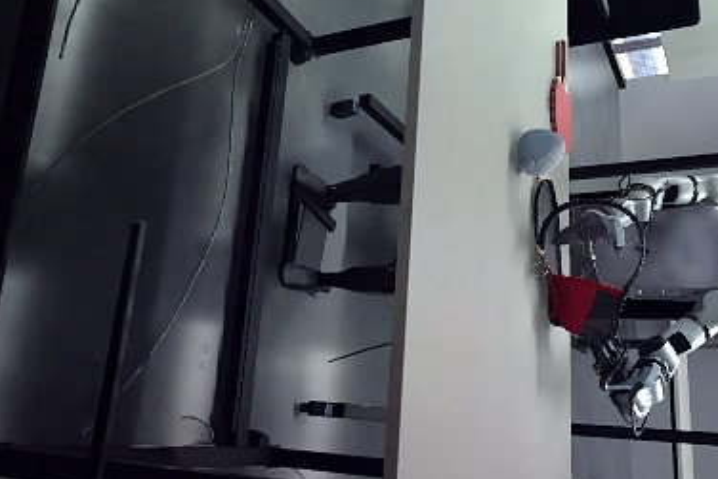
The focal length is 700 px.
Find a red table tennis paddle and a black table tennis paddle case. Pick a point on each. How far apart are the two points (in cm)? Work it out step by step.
Red table tennis paddle: at (560, 119), depth ≈ 146.4 cm
Black table tennis paddle case: at (598, 273), depth ≈ 123.3 cm
Difference in the image plane ≈ 30.4 cm
Depth difference = 146.4 - 123.3 = 23.1 cm
Straight-line distance = √(difference in the image plane² + depth difference²) = √(30.4² + 23.1²) = 38.2 cm
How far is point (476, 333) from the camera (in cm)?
95.7
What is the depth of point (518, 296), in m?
1.150
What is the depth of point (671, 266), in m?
1.572
